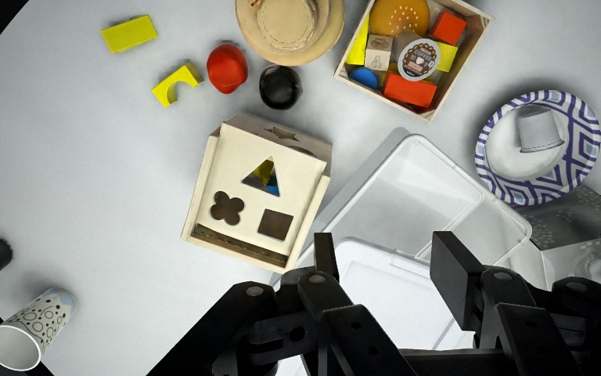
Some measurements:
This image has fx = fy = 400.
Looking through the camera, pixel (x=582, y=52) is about 19.6 inches away.
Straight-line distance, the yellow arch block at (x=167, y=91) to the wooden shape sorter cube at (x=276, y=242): 9.8 inches.
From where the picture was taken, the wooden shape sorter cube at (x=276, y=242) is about 19.0 inches away.
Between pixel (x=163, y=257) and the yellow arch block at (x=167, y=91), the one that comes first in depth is the yellow arch block at (x=167, y=91).
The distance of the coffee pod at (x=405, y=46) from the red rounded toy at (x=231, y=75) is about 8.4 inches.
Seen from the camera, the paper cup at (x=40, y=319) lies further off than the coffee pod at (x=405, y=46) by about 6.9 inches.
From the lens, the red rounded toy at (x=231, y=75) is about 19.8 inches away.
